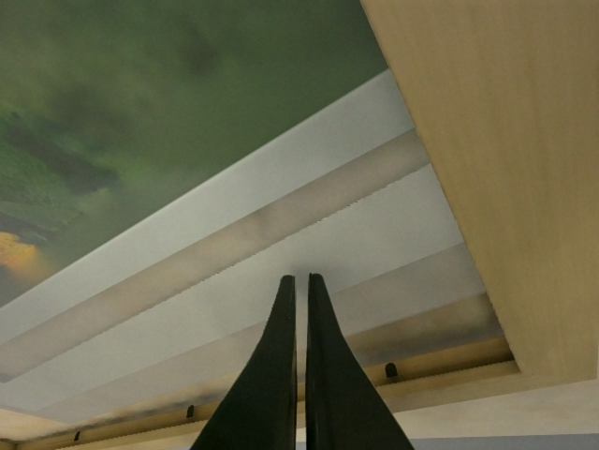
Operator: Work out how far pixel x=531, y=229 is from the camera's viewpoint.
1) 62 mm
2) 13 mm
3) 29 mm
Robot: 1)
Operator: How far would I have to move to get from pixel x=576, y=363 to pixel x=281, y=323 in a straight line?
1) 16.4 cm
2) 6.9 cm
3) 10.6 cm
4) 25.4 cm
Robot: 3)
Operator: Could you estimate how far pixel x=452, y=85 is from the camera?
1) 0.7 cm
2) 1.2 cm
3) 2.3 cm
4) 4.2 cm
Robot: 4)
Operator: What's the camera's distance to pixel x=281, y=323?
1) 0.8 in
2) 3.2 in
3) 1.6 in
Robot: 2)
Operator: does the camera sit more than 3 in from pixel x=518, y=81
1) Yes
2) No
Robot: 2)
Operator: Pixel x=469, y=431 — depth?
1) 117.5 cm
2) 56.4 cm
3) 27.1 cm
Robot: 3)
